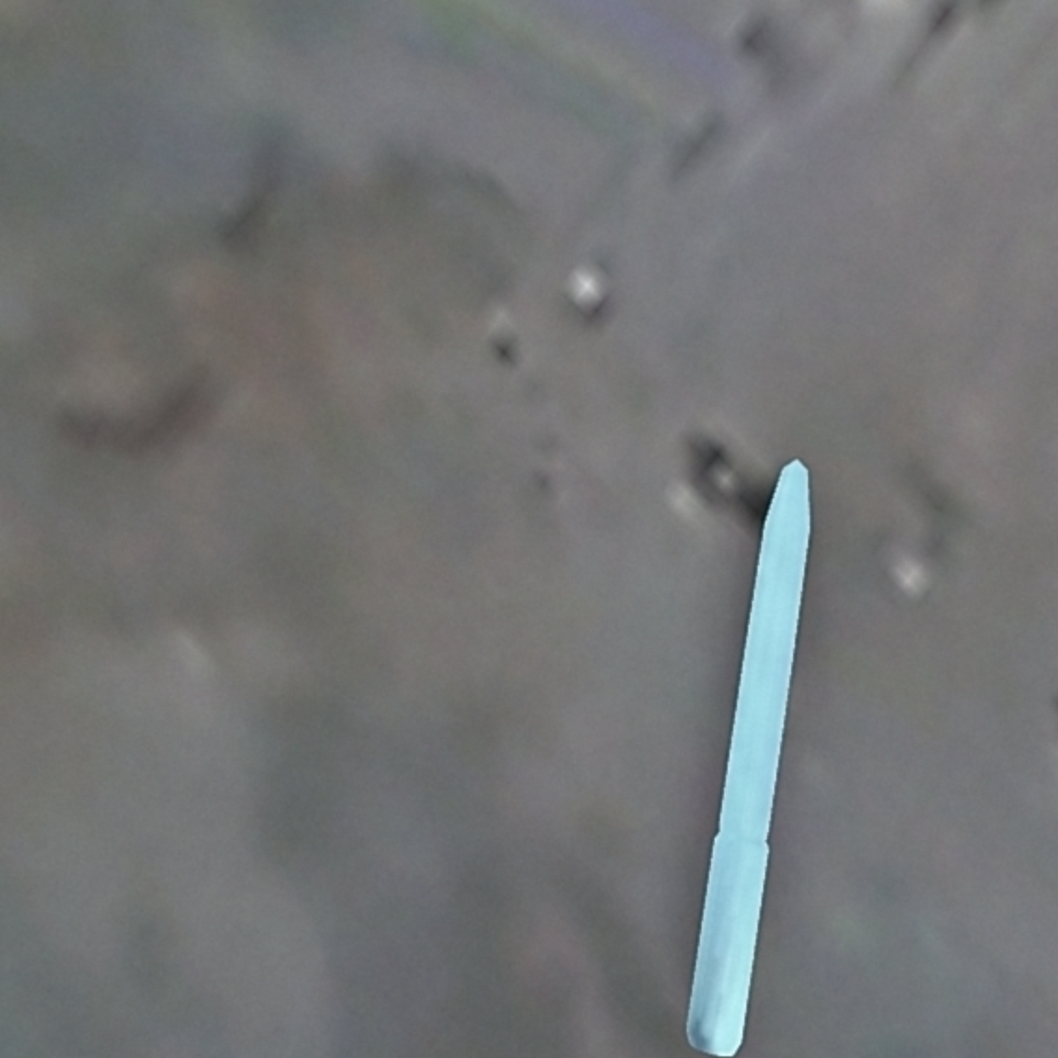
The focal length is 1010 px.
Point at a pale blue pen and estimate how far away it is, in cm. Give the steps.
Pixel: (788, 543)
Endpoints: (711, 1054), (796, 461)
Span in pixels = sqrt((796 - 711)^2 + (1054 - 461)^2) = 599 px
True span: about 10.6 cm
Distance from the camera = focal length * true span / span in pixels = 1010 * 10.6 / 599 = 17.9 cm
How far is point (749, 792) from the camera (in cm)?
17.7
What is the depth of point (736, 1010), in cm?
17.2
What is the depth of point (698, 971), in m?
0.17
